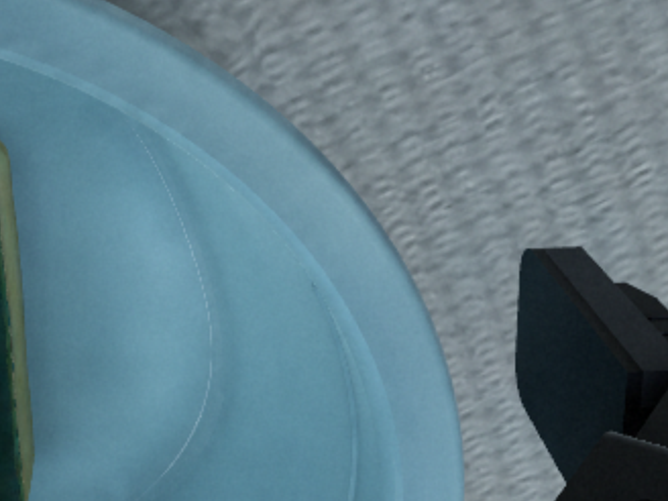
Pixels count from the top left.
The spot at (100, 106) is how far from the camera? Reply in plain English.
Close to 11.3 inches.
Camera distance of the spot at (428, 241)? Reply in plain English.
Depth: 12.9 inches.
How far away does the spot at (351, 259) sit from the point where this was shot? Reply in plain English.
Roughly 8.4 inches from the viewpoint.
What's the range from the camera to the spot at (125, 400)? Reply in plain English.
Maybe 13.0 inches.
In the actual world, the spot at (125, 400) is how far from the spot at (428, 241)? Reply in plain English.
3.9 inches or so.
depth of the spot at (115, 430)
Reply in plain English.
13.2 inches or so.
